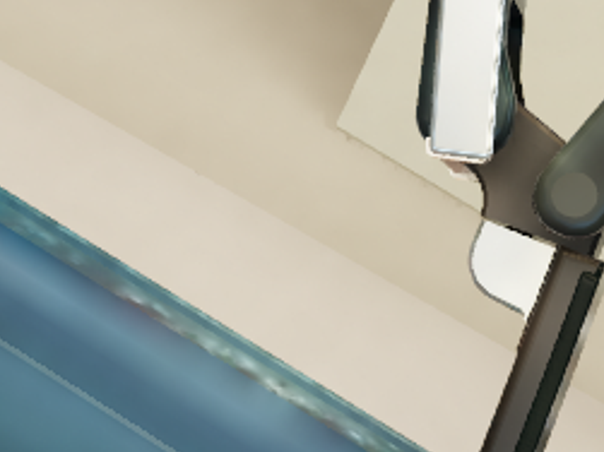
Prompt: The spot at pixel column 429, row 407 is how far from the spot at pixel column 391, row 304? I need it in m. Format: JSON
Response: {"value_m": 0.17}

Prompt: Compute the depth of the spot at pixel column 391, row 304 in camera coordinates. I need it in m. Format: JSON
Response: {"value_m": 2.10}

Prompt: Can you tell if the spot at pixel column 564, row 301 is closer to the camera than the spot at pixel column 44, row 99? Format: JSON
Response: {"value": true}

